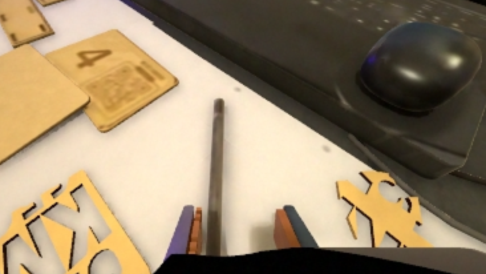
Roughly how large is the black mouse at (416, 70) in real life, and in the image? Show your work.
Physical size ≈ 6.3 cm
Edges: (394, 105), (446, 26)
Size in pixels = √((446 - 394)² + (105 - 26)²) = 95 px
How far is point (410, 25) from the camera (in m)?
0.148
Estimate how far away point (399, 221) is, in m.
0.125
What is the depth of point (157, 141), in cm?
15.1
